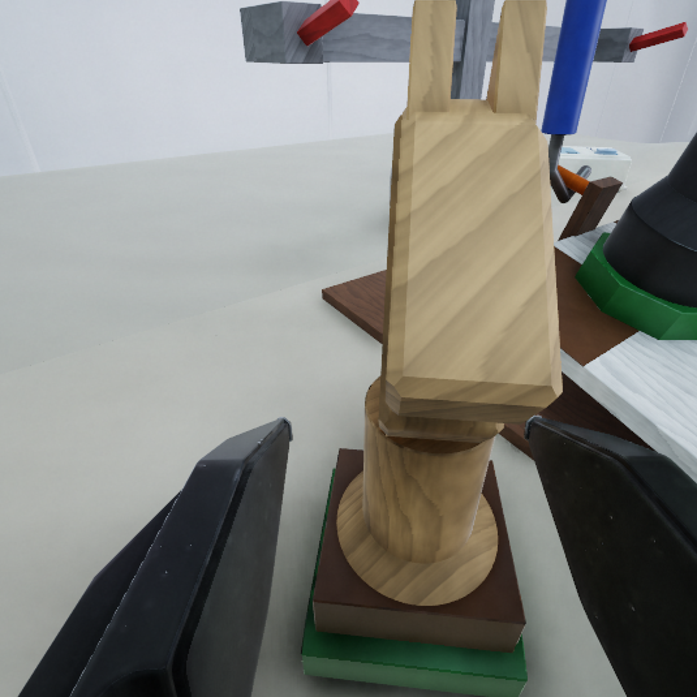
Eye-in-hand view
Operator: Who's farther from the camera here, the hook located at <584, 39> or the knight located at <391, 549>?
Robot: The hook.
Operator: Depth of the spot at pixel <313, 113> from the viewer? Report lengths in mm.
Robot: 637 mm.
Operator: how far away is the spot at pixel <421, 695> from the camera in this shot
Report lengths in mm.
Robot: 95 mm.
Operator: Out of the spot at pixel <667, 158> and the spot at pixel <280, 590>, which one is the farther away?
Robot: The spot at pixel <667, 158>.
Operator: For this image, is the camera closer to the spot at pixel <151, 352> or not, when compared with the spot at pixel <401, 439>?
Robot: No.
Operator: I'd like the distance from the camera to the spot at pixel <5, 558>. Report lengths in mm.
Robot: 121 mm.
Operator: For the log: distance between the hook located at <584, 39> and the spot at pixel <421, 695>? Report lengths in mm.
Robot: 196 mm.
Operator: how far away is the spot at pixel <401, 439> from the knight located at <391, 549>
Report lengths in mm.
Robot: 29 mm.
